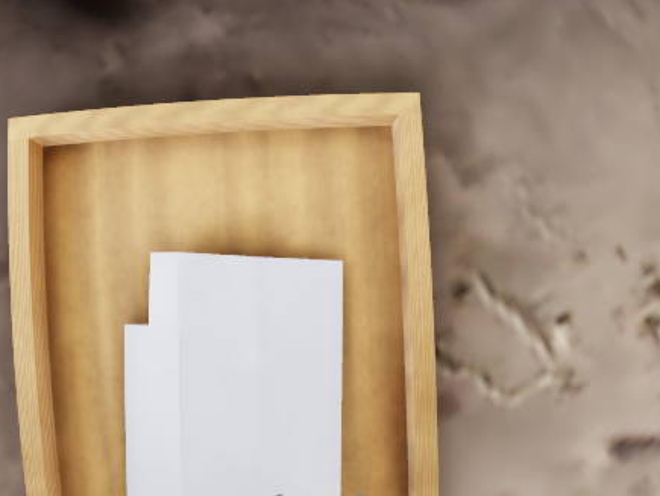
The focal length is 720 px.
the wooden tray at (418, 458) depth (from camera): 9.7 inches.
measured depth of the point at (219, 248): 10.4 inches.
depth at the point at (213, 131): 10.4 inches.
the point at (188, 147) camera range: 10.4 inches.
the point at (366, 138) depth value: 10.6 inches.
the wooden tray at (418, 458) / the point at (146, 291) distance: 4.6 inches.
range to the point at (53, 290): 10.2 inches.
